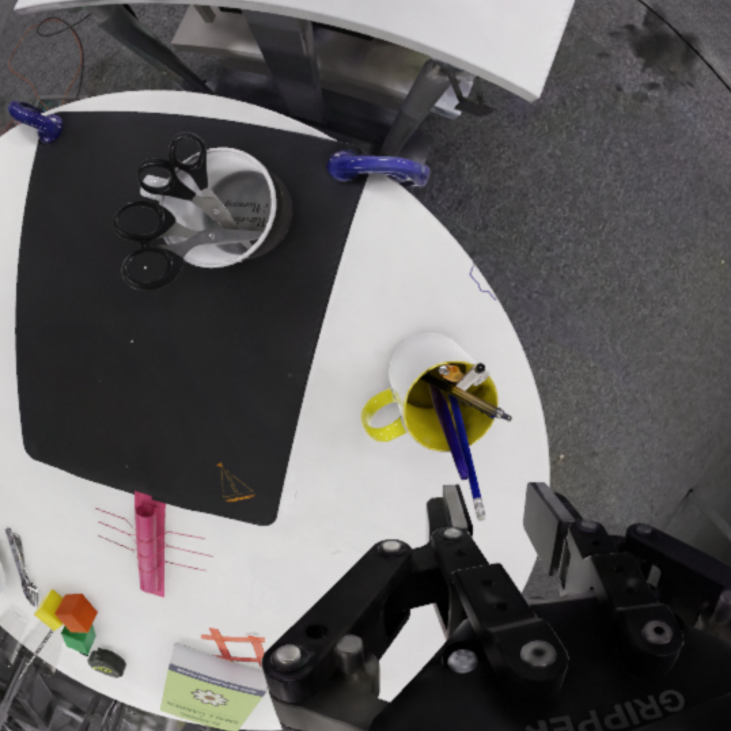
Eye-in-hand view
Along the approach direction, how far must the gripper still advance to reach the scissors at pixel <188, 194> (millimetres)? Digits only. 118
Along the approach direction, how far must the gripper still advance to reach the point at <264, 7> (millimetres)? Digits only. 165
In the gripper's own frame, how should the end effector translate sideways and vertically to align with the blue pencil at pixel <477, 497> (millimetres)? right by 24, down by 65
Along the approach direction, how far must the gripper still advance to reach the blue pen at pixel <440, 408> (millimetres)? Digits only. 208
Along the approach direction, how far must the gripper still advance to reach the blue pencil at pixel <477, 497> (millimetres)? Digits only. 142
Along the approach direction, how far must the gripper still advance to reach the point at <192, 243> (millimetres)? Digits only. 127
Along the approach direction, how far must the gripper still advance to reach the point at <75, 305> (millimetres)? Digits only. 202
